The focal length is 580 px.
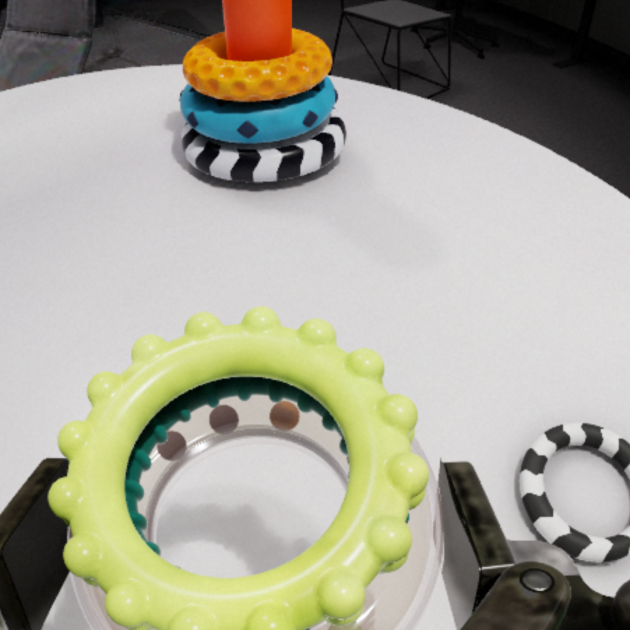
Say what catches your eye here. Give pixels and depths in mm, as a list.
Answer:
- blue ring (316, 105): 322 mm
- orange yellow ring (306, 63): 302 mm

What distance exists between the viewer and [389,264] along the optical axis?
0.293 metres

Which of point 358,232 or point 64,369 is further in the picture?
point 358,232

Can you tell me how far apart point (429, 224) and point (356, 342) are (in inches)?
4.04

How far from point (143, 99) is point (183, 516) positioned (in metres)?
0.359

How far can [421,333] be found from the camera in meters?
0.260

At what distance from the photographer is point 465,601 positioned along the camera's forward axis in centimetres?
9.2

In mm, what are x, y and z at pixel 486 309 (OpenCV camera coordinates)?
(83, -4, 273)

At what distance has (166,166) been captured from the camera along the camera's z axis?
357 mm

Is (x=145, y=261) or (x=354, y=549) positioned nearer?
(x=354, y=549)

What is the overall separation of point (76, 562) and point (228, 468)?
12.8 centimetres

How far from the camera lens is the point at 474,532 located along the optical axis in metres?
0.093

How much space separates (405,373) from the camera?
243mm

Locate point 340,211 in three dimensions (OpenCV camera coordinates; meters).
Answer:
(0.014, -0.059, 0.324)

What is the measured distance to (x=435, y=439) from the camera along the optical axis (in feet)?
0.720

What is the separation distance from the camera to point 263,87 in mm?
297

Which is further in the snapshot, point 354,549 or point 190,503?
point 190,503

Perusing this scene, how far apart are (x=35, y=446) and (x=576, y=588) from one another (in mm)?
203
